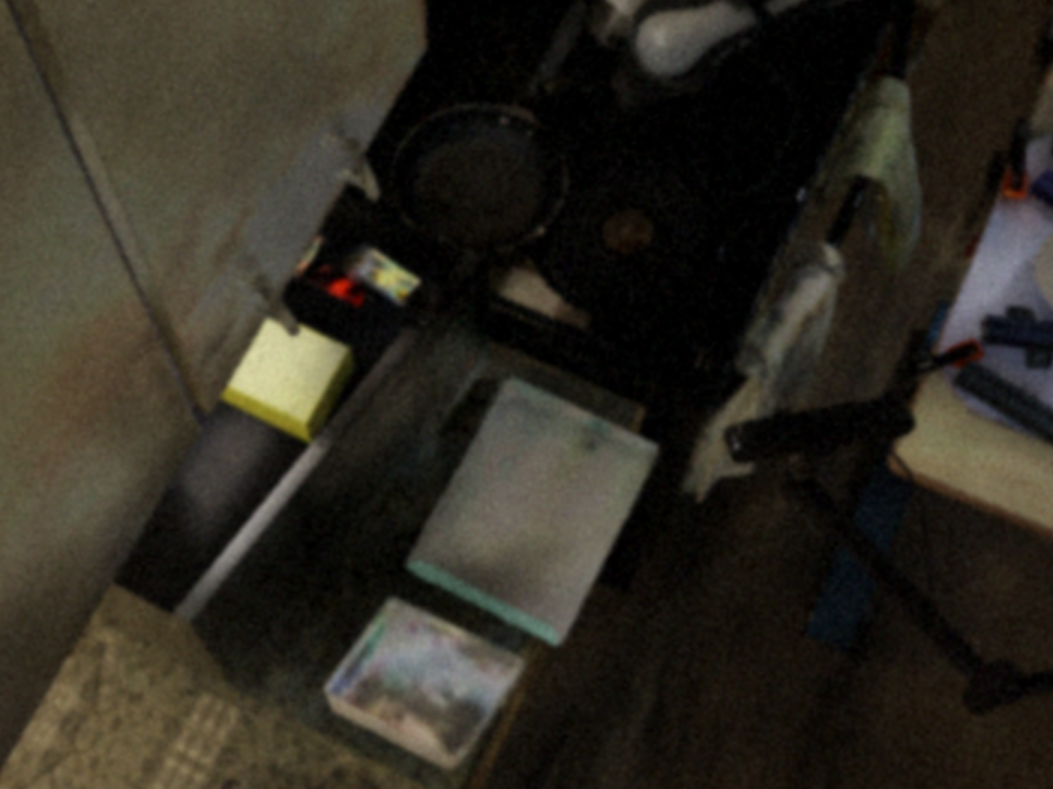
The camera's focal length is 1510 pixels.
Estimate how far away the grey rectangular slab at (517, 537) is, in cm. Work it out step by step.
Physical size ≈ 27.2 cm
Opposite edges: (481, 608), (582, 411)
Apparent size = √((582 − 481)² + (608 − 411)²) = 221 px
Distance = focal length × physical size / apparent size = 1510 × 27.2 / 221 = 185.8 cm
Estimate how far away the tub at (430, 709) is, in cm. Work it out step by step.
Physical size ≈ 16.5 cm
Opposite edges: (354, 646), (491, 718)
Apparent size = √((491 − 354)² + (718 − 646)²) = 155 px
Distance = focal length × physical size / apparent size = 1510 × 16.5 / 155 = 160.7 cm
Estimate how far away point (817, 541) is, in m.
2.609
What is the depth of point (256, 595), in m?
1.593
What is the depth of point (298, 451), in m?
1.530
